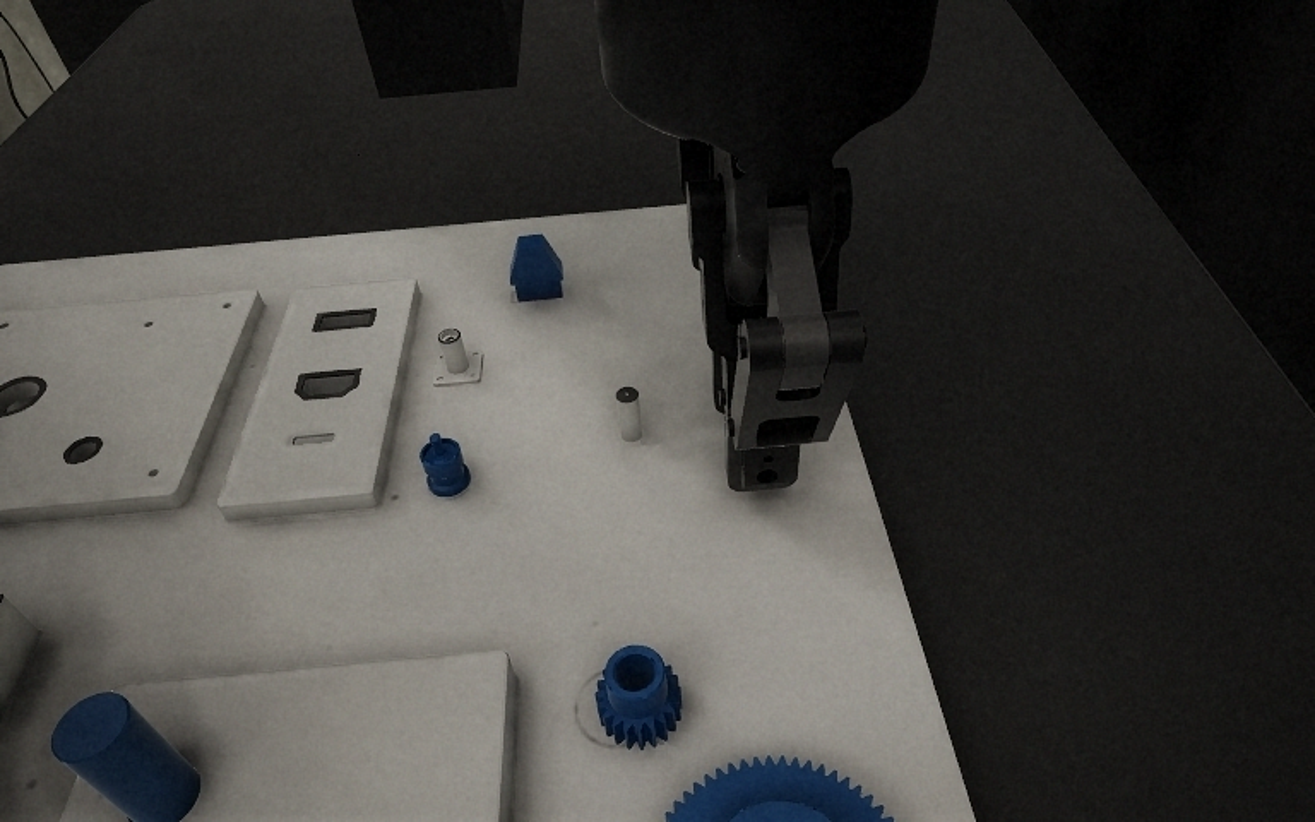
A grasp on the small blue block at pixel (531, 266) requires a jaw opening of about 2 centimetres.
Of the pair the blue peg at pixel (122, 762) and the small blue block at pixel (531, 266), the one farther out is the small blue block.
The distance separating the small blue block at pixel (531, 266) and the blue peg at pixel (122, 762) is roughly 22 centimetres.
Seen from the camera, the small blue cylinder at pixel (435, 459) lies at a depth of 29 centimetres.
